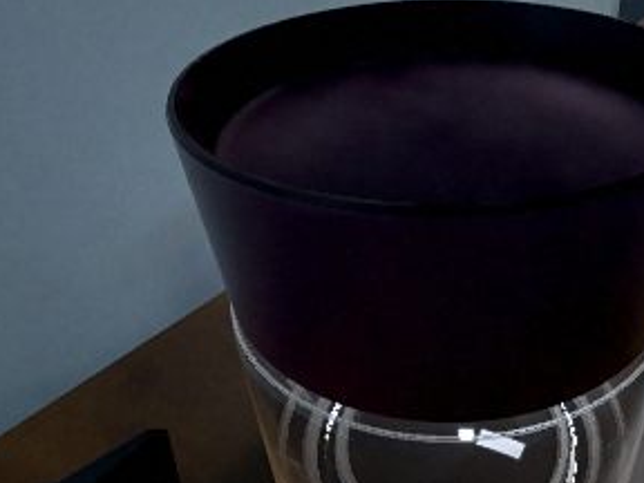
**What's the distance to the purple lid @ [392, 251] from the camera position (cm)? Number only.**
7.3

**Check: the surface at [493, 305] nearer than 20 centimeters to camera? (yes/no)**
Yes

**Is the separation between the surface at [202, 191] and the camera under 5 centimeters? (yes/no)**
No

